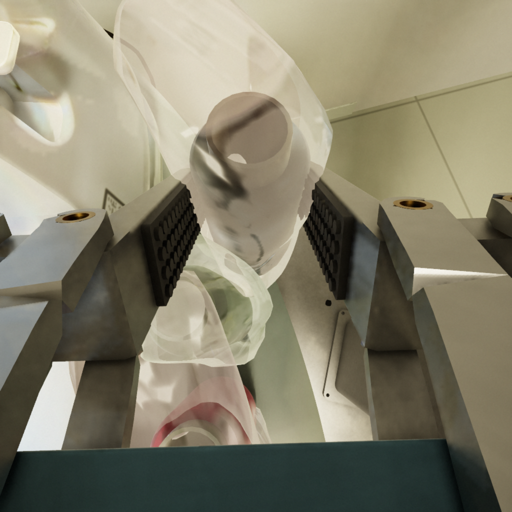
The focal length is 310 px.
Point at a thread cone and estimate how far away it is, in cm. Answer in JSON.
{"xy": [231, 107], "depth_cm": 8.6}
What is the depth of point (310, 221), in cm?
9.7
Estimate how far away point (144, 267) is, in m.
0.064
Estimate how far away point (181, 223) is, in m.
0.085
